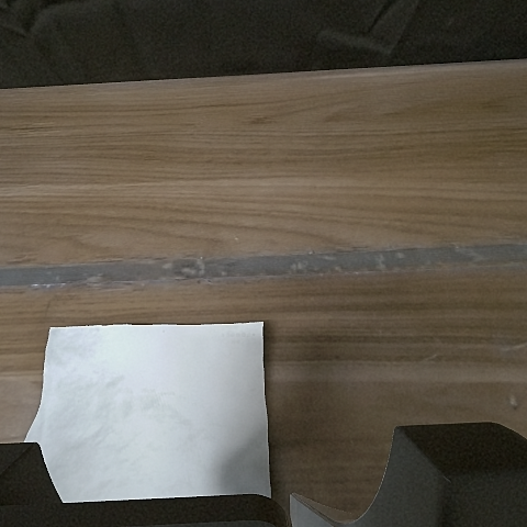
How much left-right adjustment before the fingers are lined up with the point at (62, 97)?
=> Close to 21.4 cm to the left.
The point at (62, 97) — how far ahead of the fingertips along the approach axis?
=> Around 23.6 cm to go.
